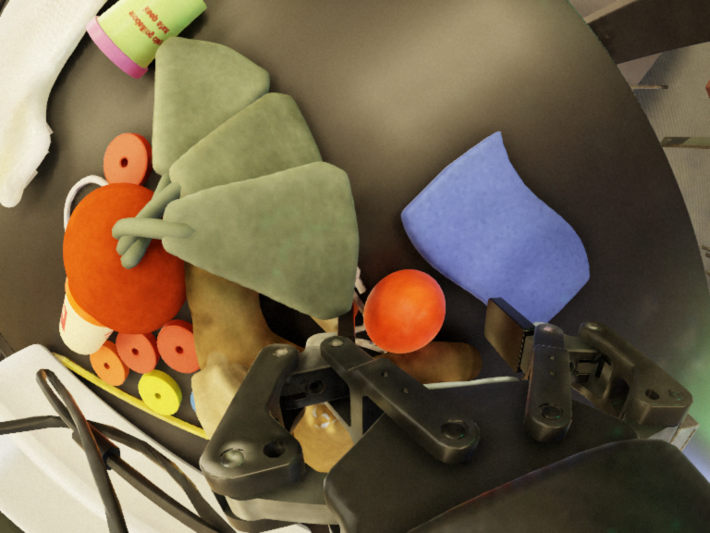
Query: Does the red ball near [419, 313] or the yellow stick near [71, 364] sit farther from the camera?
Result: The yellow stick.
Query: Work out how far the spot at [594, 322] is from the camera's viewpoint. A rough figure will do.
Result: 12 cm.
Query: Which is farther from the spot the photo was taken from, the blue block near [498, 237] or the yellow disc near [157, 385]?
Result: The yellow disc.
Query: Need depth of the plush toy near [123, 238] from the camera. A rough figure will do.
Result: 12 cm.
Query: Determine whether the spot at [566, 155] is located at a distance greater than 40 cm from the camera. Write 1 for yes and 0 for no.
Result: 0
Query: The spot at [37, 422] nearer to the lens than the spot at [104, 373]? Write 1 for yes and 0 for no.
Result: 1
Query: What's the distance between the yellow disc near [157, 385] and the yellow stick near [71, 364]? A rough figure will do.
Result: 10 cm.
